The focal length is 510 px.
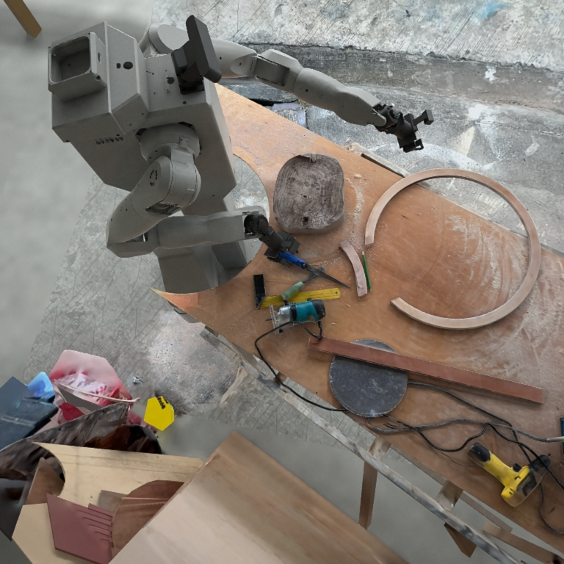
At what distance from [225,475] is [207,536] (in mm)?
363

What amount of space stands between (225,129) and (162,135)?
29.1cm

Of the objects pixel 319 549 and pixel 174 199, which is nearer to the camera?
pixel 174 199

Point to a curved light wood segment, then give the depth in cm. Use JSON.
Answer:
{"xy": [359, 269], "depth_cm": 183.1}

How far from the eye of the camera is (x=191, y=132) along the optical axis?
1350 millimetres

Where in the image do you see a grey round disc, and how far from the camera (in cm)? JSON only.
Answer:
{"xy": [369, 399], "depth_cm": 169.6}

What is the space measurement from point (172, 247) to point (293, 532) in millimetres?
1212

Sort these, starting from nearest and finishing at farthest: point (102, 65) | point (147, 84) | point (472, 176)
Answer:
1. point (102, 65)
2. point (147, 84)
3. point (472, 176)

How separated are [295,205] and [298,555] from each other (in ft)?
4.250

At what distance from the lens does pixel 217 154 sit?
4.853ft

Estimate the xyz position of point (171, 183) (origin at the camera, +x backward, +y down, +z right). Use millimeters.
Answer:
(-1287, -247, -276)

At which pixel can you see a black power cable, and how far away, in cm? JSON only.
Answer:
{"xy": [548, 441], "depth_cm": 157.8}

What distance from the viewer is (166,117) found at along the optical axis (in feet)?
4.230

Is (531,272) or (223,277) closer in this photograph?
(531,272)

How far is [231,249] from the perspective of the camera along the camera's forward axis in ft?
7.357

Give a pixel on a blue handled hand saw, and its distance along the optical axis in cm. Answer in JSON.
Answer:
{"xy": [308, 267], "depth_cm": 184.8}

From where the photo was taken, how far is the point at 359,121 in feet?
5.437

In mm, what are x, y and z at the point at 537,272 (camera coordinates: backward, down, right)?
(-1778, -32, 881)

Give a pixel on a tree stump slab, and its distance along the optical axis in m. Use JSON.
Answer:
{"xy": [304, 198], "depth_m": 1.885}

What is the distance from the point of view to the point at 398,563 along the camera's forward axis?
2.194 m

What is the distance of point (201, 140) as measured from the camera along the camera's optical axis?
1.404 m

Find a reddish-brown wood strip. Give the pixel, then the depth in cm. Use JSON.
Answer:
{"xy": [356, 352], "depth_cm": 172.7}

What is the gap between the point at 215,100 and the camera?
1404 mm
